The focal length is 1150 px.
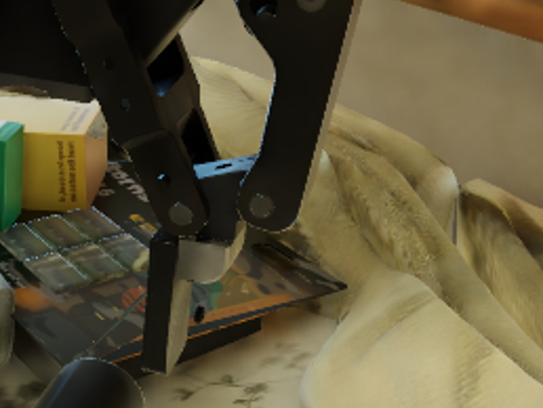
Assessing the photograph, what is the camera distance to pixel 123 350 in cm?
41.1

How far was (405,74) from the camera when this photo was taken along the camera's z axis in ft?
1.925

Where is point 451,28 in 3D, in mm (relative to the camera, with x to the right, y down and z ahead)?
(82, -81, 548)

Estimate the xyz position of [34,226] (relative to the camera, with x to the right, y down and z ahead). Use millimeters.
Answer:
(-104, 10, 496)

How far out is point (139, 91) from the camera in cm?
24.7

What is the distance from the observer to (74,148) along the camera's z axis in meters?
0.502

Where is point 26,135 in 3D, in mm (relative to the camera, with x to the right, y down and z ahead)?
(-109, -31, 502)

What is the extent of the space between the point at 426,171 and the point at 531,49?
6.7 cm

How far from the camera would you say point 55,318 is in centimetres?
42.9

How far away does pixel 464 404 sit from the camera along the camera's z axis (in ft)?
1.181

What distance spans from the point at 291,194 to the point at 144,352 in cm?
5.7

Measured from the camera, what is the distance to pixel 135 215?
51.4 centimetres

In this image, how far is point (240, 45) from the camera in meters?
0.728

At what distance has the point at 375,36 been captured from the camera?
60.1 cm
